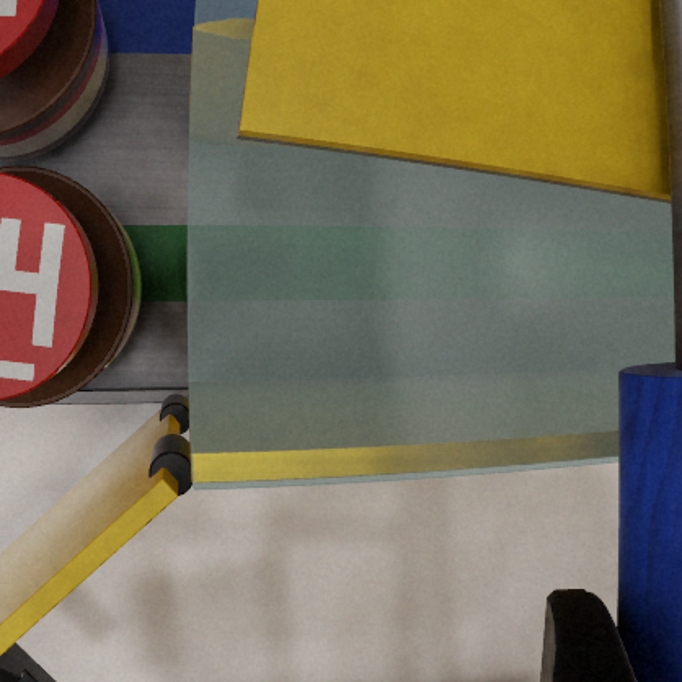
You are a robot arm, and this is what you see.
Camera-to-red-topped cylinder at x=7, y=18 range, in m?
0.116 metres
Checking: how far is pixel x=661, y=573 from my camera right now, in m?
0.094 metres
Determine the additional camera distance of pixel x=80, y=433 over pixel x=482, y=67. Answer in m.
0.088 metres
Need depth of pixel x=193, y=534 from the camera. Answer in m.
0.190 metres
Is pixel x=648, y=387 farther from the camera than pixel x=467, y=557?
No
